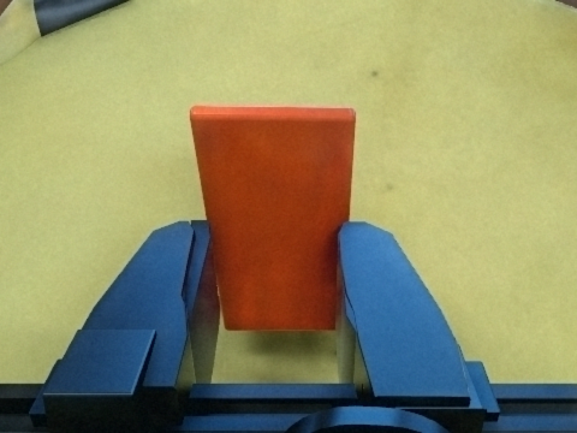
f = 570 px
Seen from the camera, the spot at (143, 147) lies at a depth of 17.4 cm.
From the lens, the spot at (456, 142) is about 17.4 cm away.
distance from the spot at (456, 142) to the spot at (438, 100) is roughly 1.6 cm
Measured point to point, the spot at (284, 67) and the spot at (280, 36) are 1.3 cm apart.
